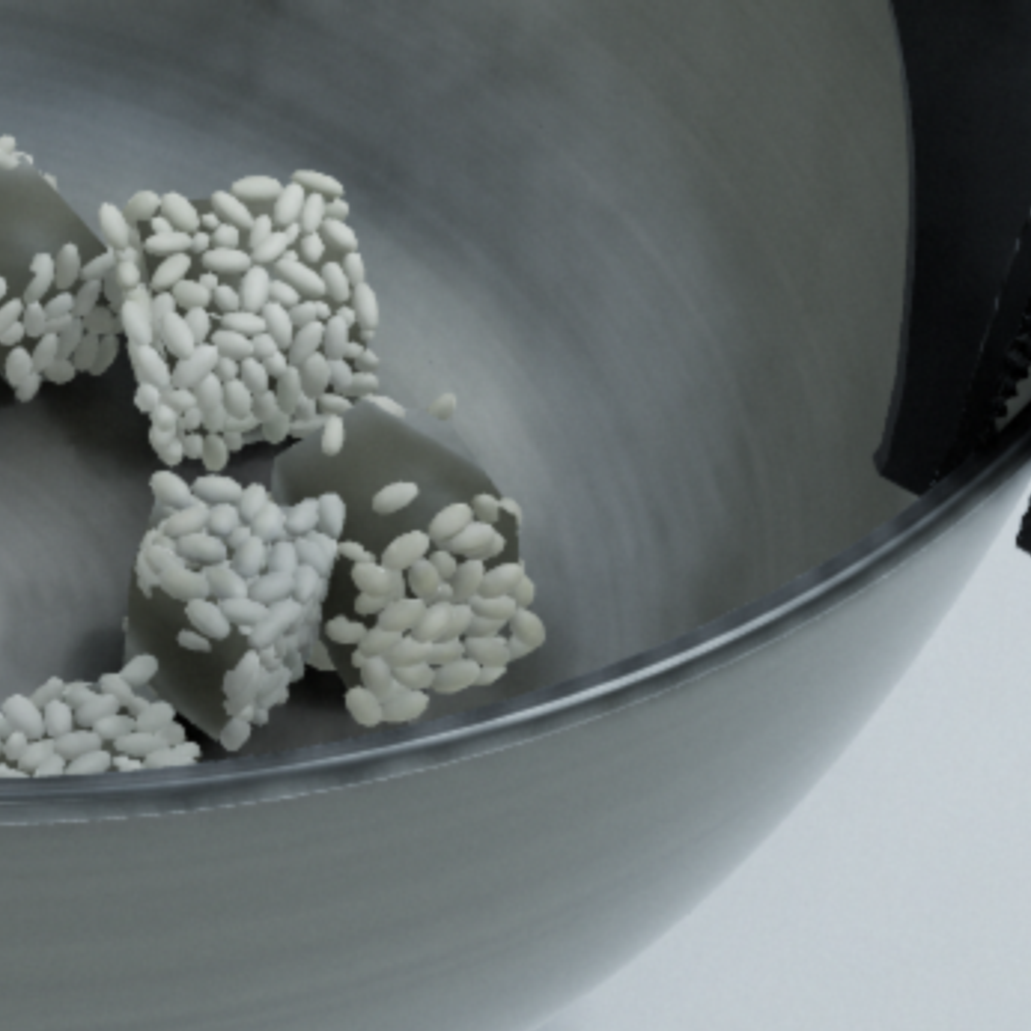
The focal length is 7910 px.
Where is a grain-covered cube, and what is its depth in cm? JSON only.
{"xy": [278, 296], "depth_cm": 68.6}
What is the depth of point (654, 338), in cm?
69.1
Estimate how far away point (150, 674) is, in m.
0.651
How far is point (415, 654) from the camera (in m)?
0.669
